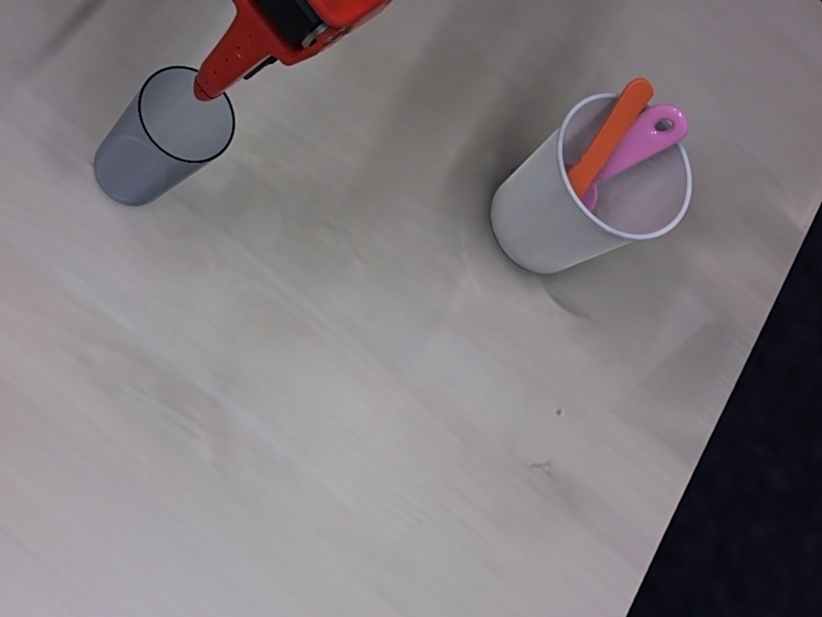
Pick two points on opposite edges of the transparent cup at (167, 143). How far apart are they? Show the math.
Actual size ≈ 4.2 cm
Opposite edges: (124, 111), (200, 168)
Size in the image = √((200 - 124)² + (168 - 111)²) = 95 px
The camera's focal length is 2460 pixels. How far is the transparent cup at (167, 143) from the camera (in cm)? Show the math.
Depth = focal length × actual size / size in the image = 2460 × 4.2 / 95 = 108.8 cm
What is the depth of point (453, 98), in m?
1.217
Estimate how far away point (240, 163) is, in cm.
114.7
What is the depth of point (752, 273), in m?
1.271
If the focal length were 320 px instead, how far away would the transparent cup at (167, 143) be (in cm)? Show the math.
Depth = focal length × actual size / size in the image = 320 × 4.2 / 95 = 14.1 cm
